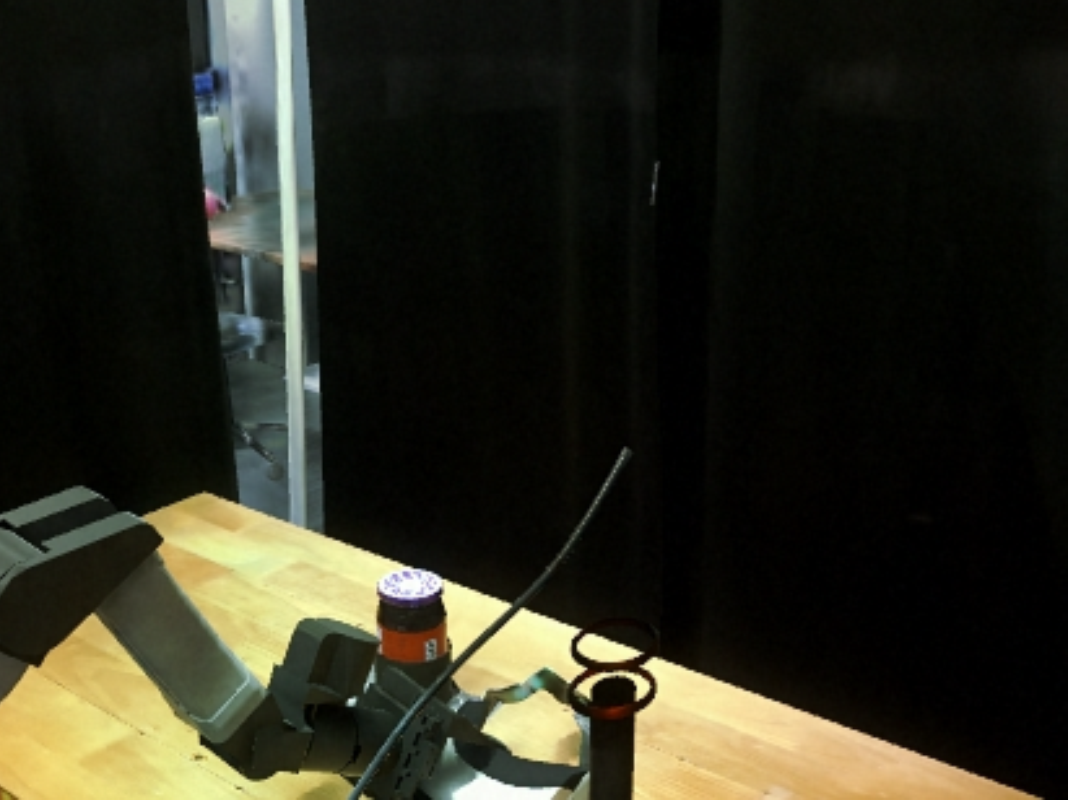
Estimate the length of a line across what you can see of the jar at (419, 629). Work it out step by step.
True size ≈ 7.0 cm
Opposite edges: (376, 629), (446, 629)
Apparent size = 446 − 376 = 70 px
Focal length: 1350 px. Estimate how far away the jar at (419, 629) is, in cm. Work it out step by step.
Depth = focal length × true size / apparent size = 1350 × 7.0 / 70 = 135.0 cm
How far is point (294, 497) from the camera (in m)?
2.33
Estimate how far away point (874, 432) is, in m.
1.52
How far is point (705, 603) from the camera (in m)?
1.79
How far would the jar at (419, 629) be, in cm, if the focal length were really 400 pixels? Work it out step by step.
Depth = focal length × true size / apparent size = 400 × 7.0 / 70 = 40.0 cm
